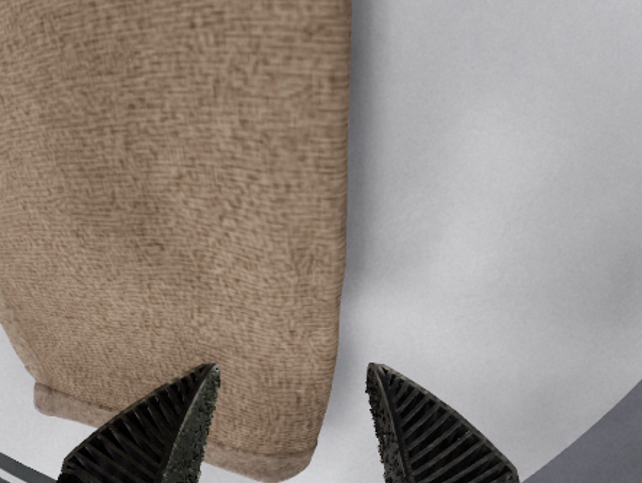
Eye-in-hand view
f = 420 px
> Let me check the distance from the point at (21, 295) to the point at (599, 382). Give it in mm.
250 millimeters
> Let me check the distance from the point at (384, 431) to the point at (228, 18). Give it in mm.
109 millimeters
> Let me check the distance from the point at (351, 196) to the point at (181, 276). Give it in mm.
59 millimeters
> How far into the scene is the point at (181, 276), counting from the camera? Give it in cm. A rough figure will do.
13 centimeters
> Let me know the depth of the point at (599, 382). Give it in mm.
151 millimeters
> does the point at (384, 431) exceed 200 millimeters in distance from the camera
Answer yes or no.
No
